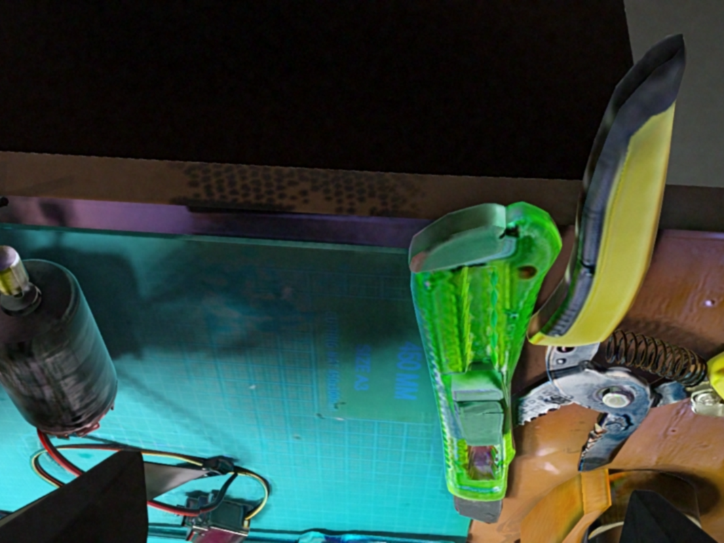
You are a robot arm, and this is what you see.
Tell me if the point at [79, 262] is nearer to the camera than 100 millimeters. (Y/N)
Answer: N.
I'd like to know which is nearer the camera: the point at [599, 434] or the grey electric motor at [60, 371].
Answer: I'd say the grey electric motor at [60, 371].
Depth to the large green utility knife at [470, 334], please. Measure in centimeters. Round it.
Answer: I'd say 25 centimeters.
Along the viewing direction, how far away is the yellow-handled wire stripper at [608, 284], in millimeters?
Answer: 221 millimeters or so.
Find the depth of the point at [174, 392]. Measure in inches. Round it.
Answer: 12 inches, roughly.
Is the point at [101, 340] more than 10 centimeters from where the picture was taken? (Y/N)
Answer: Y.
